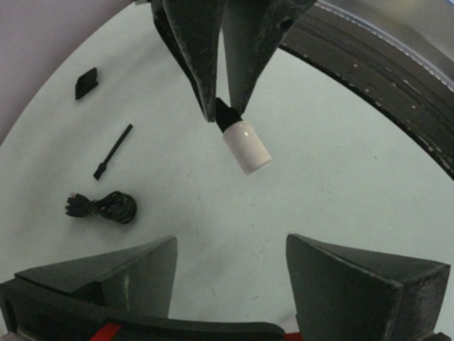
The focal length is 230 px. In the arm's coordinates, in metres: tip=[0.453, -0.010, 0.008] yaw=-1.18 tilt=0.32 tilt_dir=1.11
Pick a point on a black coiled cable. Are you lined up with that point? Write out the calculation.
Black coiled cable: at (86, 208)
Going straight down, the gripper lands at: (251, 257)
Gap right in the image ≈ -0.178 m
Gap up in the image ≈ 0.041 m
Image right, in the arm's axes = (cos(yaw), sin(yaw)) = (cos(-1.18), sin(-1.18)) = (0.381, -0.925)
Image up, in the arm's axes = (-sin(yaw), cos(yaw)) = (0.925, 0.381)
Move = gap right × image right + gap up × image up = -0.178 × (0.381, -0.925) + 0.041 × (0.925, 0.381) = (-0.030, 0.180) m
New position = tip + move = (0.453, -0.010) + (-0.030, 0.180) = (0.423, 0.170) m
Distance to move = √((-0.030)² + 0.180²) = 0.182 m
Lined up (within 0.02 m)? 0.182 ≥ 0.02, so no
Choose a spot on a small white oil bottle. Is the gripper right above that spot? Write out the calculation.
Small white oil bottle: at (240, 137)
Going straight down, the gripper lands at: (251, 257)
Gap right in the image ≈ 0.004 m
Gap up in the image ≈ 0.072 m
Image right, in the arm's axes = (cos(yaw), sin(yaw)) = (cos(-1.18), sin(-1.18)) = (0.381, -0.925)
Image up, in the arm's axes = (-sin(yaw), cos(yaw)) = (0.925, 0.381)
Move = gap right × image right + gap up × image up = 0.004 × (0.381, -0.925) + 0.072 × (0.925, 0.381) = (0.068, 0.024) m
New position = tip + move = (0.453, -0.010) + (0.068, 0.024) = (0.521, 0.014) m
Distance to move = √(0.068² + 0.024²) = 0.072 m
Lined up (within 0.02 m)? 0.072 ≥ 0.02, so no
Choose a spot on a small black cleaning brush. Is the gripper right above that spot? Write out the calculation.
Small black cleaning brush: at (100, 170)
Going straight down, the gripper lands at: (251, 257)
Gap right in the image ≈ -0.179 m
Gap up in the image ≈ 0.090 m
Image right, in the arm's axes = (cos(yaw), sin(yaw)) = (cos(-1.18), sin(-1.18)) = (0.381, -0.925)
Image up, in the arm's axes = (-sin(yaw), cos(yaw)) = (0.925, 0.381)
Move = gap right × image right + gap up × image up = -0.179 × (0.381, -0.925) + 0.090 × (0.925, 0.381) = (0.015, 0.200) m
New position = tip + move = (0.453, -0.010) + (0.015, 0.200) = (0.468, 0.190) m
Distance to move = √(0.015² + 0.200²) = 0.201 m
Lined up (within 0.02 m)? 0.201 ≥ 0.02, so no
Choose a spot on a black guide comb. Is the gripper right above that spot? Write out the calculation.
Black guide comb: at (91, 77)
Going straight down, the gripper lands at: (251, 257)
Gap right in the image ≈ -0.252 m
Gap up in the image ≈ 0.258 m
Image right, in the arm's axes = (cos(yaw), sin(yaw)) = (cos(-1.18), sin(-1.18)) = (0.381, -0.925)
Image up, in the arm's axes = (-sin(yaw), cos(yaw)) = (0.925, 0.381)
Move = gap right × image right + gap up × image up = -0.252 × (0.381, -0.925) + 0.258 × (0.925, 0.381) = (0.143, 0.331) m
New position = tip + move = (0.453, -0.010) + (0.143, 0.331) = (0.596, 0.321) m
Distance to move = √(0.143² + 0.331²) = 0.361 m
Lined up (within 0.02 m)? 0.361 ≥ 0.02, so no
